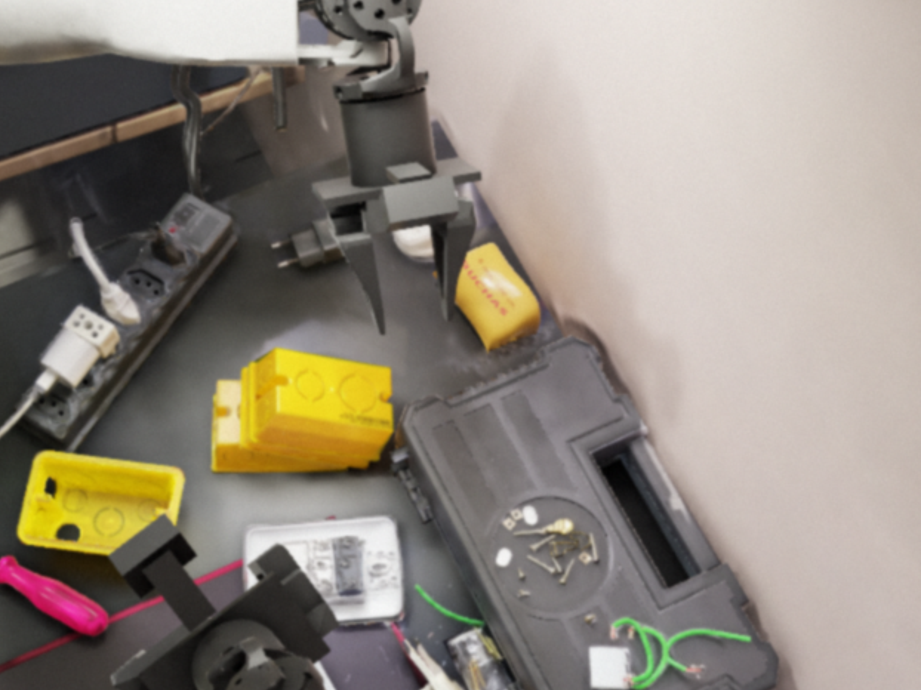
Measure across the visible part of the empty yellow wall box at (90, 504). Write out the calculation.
Physical span ≈ 11.7 cm
Edge pixels: (25, 496), (177, 515)
Apparent span = √((177 - 25)² + (515 - 496)²) = 153 px
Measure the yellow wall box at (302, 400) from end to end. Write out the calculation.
Physical span ≈ 11.2 cm
Edge pixels: (247, 392), (392, 414)
Apparent span = √((392 - 247)² + (414 - 392)²) = 147 px
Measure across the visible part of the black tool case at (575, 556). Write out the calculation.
Physical span ≈ 18.0 cm
Edge pixels: (479, 606), (685, 500)
Apparent span = √((685 - 479)² + (606 - 500)²) = 232 px
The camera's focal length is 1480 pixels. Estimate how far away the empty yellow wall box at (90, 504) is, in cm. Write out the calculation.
Depth = focal length × physical span / apparent span = 1480 × 11.7 / 153 = 113.2 cm
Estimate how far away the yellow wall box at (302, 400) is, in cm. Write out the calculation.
Depth = focal length × physical span / apparent span = 1480 × 11.2 / 147 = 112.8 cm
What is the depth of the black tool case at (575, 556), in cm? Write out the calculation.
Depth = focal length × physical span / apparent span = 1480 × 18.0 / 232 = 114.8 cm
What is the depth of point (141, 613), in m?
1.13
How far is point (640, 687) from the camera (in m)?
1.05
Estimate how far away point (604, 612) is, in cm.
107.8
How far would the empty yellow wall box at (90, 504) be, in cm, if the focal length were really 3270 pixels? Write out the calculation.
Depth = focal length × physical span / apparent span = 3270 × 11.7 / 153 = 250.1 cm
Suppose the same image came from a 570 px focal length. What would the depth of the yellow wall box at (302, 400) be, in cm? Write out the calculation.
Depth = focal length × physical span / apparent span = 570 × 11.2 / 147 = 43.4 cm
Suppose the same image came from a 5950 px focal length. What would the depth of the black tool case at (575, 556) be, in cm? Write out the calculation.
Depth = focal length × physical span / apparent span = 5950 × 18.0 / 232 = 461.6 cm
